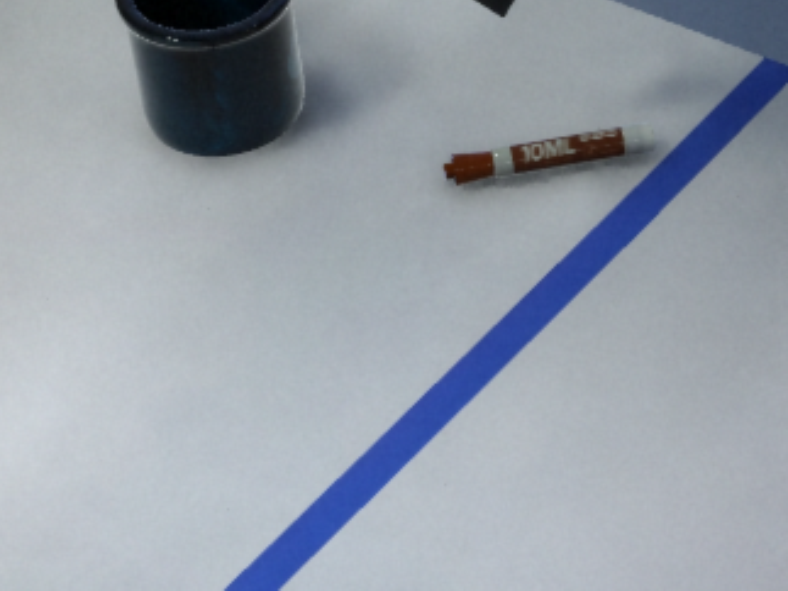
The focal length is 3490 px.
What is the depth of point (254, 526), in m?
1.820
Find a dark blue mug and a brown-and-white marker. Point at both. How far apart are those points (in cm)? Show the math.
Dark blue mug: at (218, 47), depth: about 198.8 cm
Brown-and-white marker: at (506, 164), depth: about 198.8 cm
Offset across the image: about 17.7 cm
Depth offset = 198.8 - 198.8 = 0.0 cm
Straight-line distance = sqrt(offset across the image^2 + depth offset^2) = sqrt(17.7^2 + 0.0^2) = 17.7 cm
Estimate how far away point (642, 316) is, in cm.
189.9
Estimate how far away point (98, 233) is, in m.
2.011
